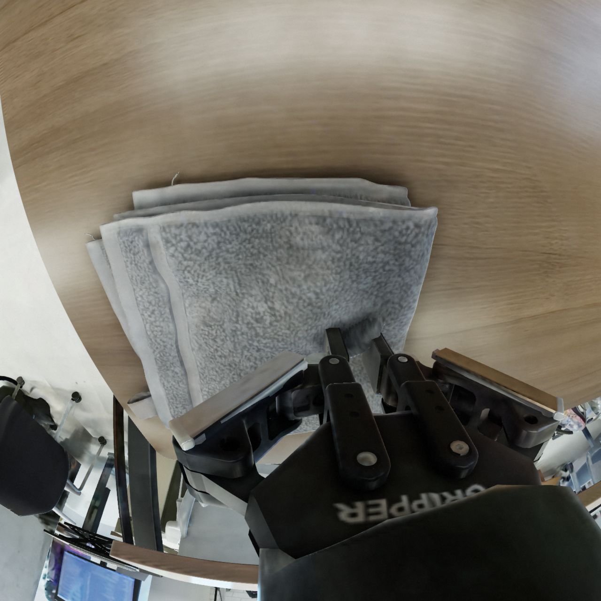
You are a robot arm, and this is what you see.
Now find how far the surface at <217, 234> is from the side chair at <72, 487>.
The estimated distance from the surface at <217, 234> to the side chair at <72, 487> is 199.7 centimetres.
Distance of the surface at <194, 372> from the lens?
The camera is separated from the surface at <194, 372> by 18.2 centimetres.
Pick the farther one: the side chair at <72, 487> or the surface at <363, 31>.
As for the side chair at <72, 487> and the surface at <363, 31>, the farther away is the side chair at <72, 487>.
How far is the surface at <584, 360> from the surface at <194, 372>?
Straight-line distance, the surface at <584, 360> to the surface at <194, 372>: 36.1 centimetres.
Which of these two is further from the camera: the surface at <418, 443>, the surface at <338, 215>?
Measured from the camera, the farther of the surface at <418, 443> and the surface at <338, 215> is the surface at <338, 215>.
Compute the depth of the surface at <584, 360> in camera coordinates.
By my estimate, the surface at <584, 360> is 21.5 centimetres from the camera.
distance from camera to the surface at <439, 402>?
The surface at <439, 402> lies at roughly 8.6 centimetres from the camera.
